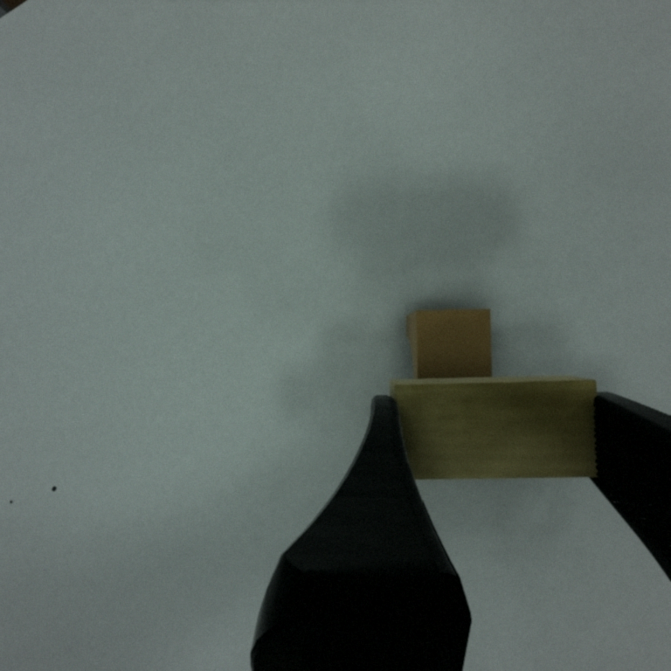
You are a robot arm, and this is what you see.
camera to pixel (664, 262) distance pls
approx. 15.8cm

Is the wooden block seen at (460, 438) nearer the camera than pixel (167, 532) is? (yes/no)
yes

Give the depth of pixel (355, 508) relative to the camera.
approx. 5.6cm

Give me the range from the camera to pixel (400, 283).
approx. 16.3cm

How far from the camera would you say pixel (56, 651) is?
approx. 16.6cm

